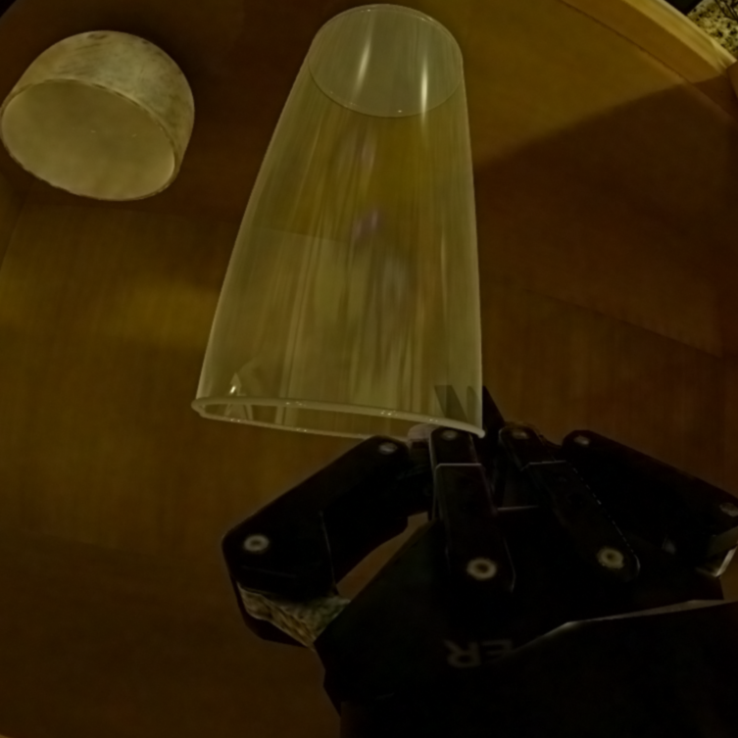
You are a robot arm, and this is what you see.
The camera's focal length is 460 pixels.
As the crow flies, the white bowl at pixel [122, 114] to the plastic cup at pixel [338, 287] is 22.7 cm.
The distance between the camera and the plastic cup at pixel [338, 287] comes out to 11.6 cm.
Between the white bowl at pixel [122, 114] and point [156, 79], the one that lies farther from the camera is the white bowl at pixel [122, 114].
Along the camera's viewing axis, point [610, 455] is 11.3 cm out.
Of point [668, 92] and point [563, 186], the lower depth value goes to point [668, 92].
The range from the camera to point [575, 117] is 21.0 cm.
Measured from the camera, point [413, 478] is 12.1 cm away.
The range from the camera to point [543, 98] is 20.3 cm.
